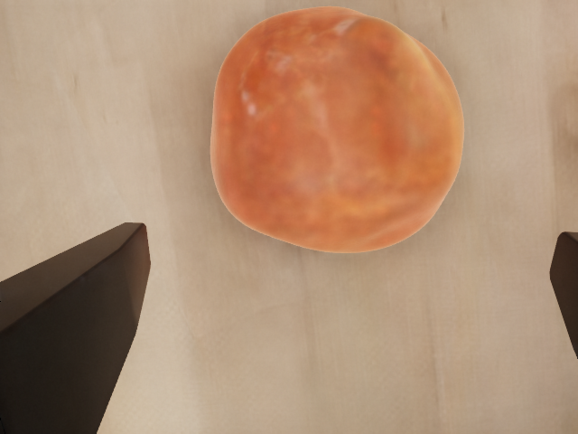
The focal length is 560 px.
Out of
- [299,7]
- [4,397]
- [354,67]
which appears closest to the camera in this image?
[4,397]

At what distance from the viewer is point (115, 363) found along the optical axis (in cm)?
9.6

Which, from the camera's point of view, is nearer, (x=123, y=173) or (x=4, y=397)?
(x=4, y=397)

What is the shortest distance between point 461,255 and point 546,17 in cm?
8.8

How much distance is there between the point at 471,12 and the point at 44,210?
6.72 inches

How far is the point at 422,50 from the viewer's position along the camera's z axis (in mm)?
154

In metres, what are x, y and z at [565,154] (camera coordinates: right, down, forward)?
(0.100, -0.023, 0.201)

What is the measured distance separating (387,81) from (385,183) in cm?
2.5

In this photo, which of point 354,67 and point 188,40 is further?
point 188,40

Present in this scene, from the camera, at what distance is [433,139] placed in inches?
5.59

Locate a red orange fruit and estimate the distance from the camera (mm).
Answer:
(313, 151), 138 mm

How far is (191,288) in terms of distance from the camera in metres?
0.214

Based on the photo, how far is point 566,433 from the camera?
8.59 inches

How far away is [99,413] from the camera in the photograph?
0.300ft

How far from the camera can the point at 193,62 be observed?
20.0cm

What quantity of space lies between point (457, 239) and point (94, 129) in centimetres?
14.0

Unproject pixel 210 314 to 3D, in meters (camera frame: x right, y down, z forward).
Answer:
(-0.030, 0.037, 0.215)

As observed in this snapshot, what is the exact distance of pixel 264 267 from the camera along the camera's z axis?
8.32 inches
